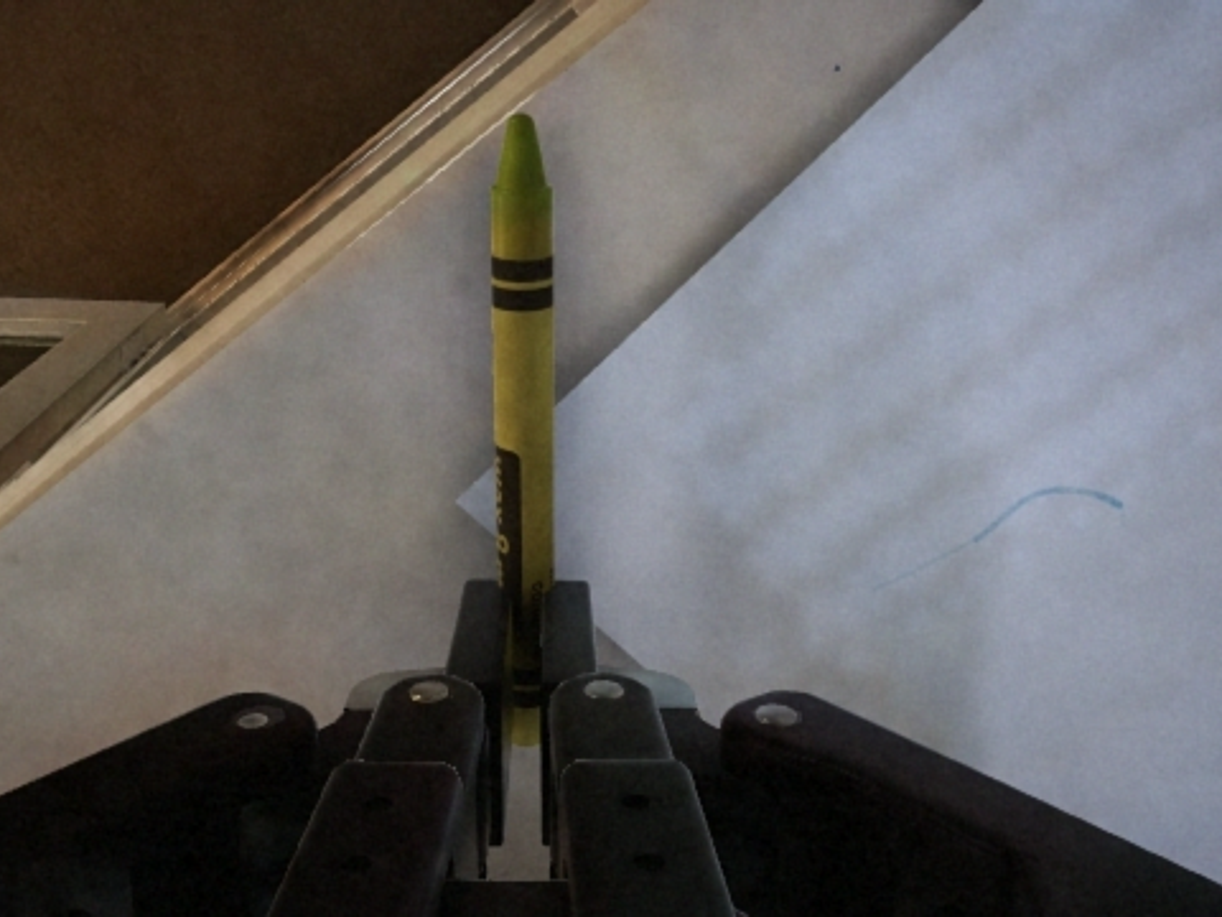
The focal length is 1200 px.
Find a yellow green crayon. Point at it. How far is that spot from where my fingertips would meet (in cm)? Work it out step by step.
Where the fingertips would meet: at (527, 642), depth ~ 18.0 cm
Yellow green crayon: at (530, 205), depth ~ 14.8 cm
Forward = object depth - fingertip depth = 14.8 - 18.0 = -3.2 cm
Right of the fingertips ~ 0.1 cm
Down from the fingertips ~ -5.9 cm
Distance = sqrt(forward**2 + right**2 + down**2) = sqrt((-3.2)**2 + 0.1**2 + (-5.9)**2) = 6.7 cm
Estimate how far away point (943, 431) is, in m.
0.193
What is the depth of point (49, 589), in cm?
20.4
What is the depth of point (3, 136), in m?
1.227
